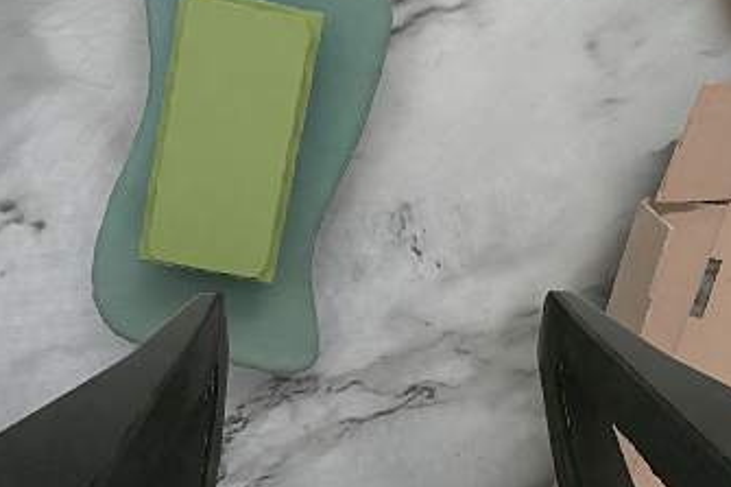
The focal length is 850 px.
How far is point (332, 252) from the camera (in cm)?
25.1
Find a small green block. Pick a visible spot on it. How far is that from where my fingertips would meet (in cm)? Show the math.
Where the fingertips would meet: pixel (382, 326), depth ~ 14.6 cm
Small green block: pixel (230, 173), depth ~ 18.8 cm
Forward = object depth - fingertip depth = 18.8 - 14.6 = 4.2 cm
Right of the fingertips ~ -3.2 cm
Down from the fingertips ~ -2.8 cm
Total distance = sqrt(forward**2 + right**2 + down**2) = sqrt(4.2**2 + (-3.2)**2 + (-2.8)**2) = 6.0 cm
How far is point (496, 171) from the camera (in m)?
0.249
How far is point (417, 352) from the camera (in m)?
0.261
